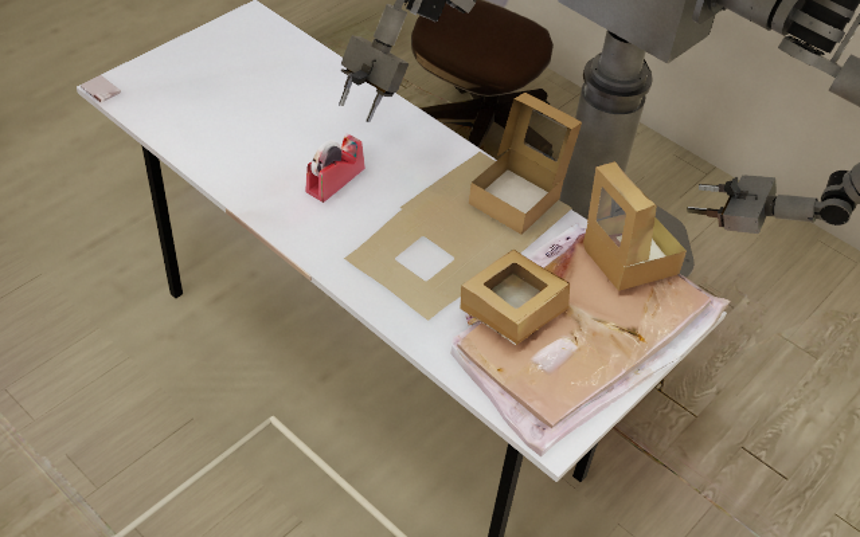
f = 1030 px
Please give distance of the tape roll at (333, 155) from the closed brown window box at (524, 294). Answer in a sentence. The closed brown window box at (524, 294) lies at a distance from the tape roll at (333, 155) of about 0.60 metres.
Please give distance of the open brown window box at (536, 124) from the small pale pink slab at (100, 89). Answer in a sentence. The small pale pink slab at (100, 89) lies at a distance from the open brown window box at (536, 124) of about 1.13 metres.
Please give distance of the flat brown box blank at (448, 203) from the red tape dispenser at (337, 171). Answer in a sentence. The red tape dispenser at (337, 171) lies at a distance from the flat brown box blank at (448, 203) of about 0.27 metres.
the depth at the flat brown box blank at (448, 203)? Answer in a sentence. In camera coordinates, the flat brown box blank at (448, 203) has a depth of 2.46 metres.
